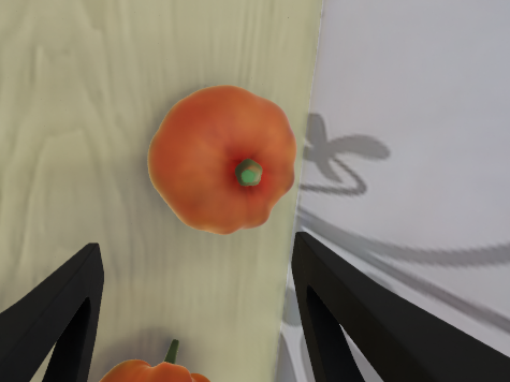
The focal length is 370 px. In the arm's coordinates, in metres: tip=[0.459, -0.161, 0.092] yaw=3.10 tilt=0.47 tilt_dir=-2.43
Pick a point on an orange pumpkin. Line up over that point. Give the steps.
Orange pumpkin: pixel (216, 177)
Going straight down, the gripper lands at: (123, 167)
Error right in the picture ≈ 0.034 m
Error up in the picture ≈ 0.004 m
Picture right, in the arm's axes = (cos(yaw), sin(yaw)) = (cos(3.10), sin(3.10)) = (-0.999, 0.042)
Picture up, in the arm's axes = (-sin(yaw), cos(yaw)) = (-0.042, -0.999)
Move = error right × picture right + error up × picture up = 0.034 × (-0.999, 0.042) + 0.004 × (-0.042, -0.999) = (-0.034, -0.003) m
Goal = tip + move = (0.459, -0.161) + (-0.034, -0.003) = (0.425, -0.164) m
Distance to move = √((-0.034)² + (-0.003)²) = 0.034 m
Lined up before moving (within 0.02 m)? 0.034 ≥ 0.02, so no
